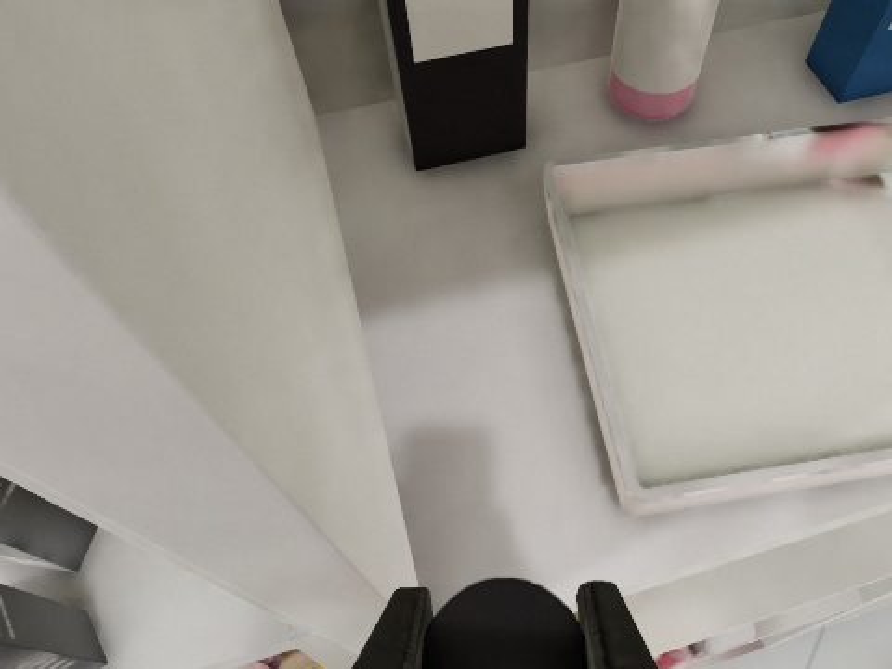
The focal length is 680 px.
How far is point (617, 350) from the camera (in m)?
0.314
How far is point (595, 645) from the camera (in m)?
0.082
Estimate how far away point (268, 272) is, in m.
0.120
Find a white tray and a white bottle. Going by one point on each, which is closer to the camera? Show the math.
White tray: at (855, 281), depth ~ 33.2 cm
White bottle: at (643, 88), depth ~ 37.4 cm
Comparison: 33.2 < 37.4
Answer: white tray
